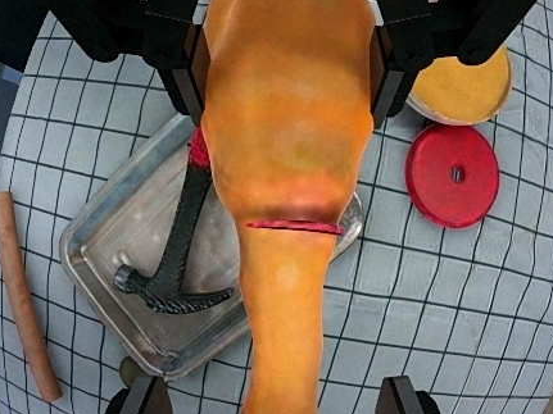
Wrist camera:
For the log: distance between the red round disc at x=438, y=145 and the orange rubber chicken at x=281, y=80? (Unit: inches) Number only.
8.6
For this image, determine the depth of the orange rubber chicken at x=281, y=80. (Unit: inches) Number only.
4.0
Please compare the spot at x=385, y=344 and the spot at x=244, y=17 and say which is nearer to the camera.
spot at x=244, y=17
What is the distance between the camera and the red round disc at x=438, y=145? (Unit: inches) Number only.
10.7
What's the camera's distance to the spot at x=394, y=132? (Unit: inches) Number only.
11.3
